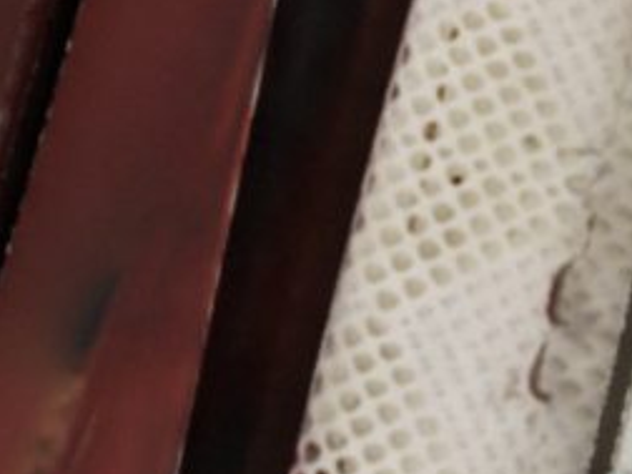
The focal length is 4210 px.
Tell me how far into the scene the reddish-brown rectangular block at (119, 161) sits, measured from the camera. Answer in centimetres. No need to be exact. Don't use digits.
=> One hundred five centimetres.
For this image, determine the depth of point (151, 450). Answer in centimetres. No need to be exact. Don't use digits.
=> One hundred three centimetres.
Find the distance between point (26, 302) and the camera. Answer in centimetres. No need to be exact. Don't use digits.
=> One hundred four centimetres.
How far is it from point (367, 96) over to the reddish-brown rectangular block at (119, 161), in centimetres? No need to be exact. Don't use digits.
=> Seven centimetres.
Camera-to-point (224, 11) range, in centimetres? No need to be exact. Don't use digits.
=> One hundred six centimetres.
